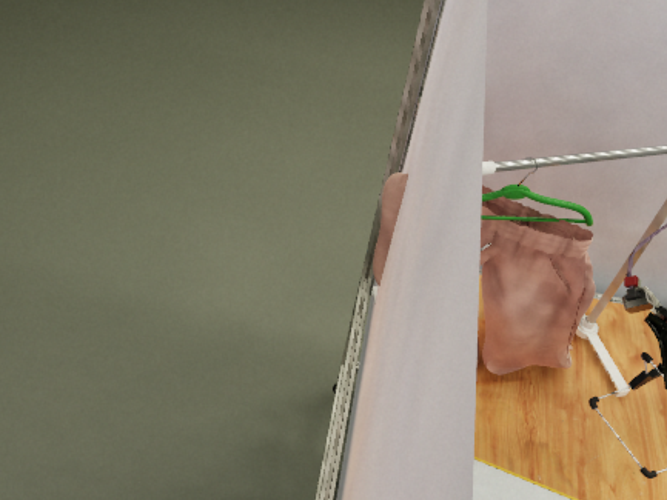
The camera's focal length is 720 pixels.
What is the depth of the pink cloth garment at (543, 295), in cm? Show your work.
Physical size ≈ 22.2 cm
Edge pixels: (482, 297), (594, 294)
Size in the image = √((594 - 482)² + (297 - 294)²) = 112 px
Depth = focal length · physical size / size in the image = 720 · 22.2 / 112 = 142.7 cm
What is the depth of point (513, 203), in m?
1.299
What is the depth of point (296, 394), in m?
2.376
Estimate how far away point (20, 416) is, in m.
2.197
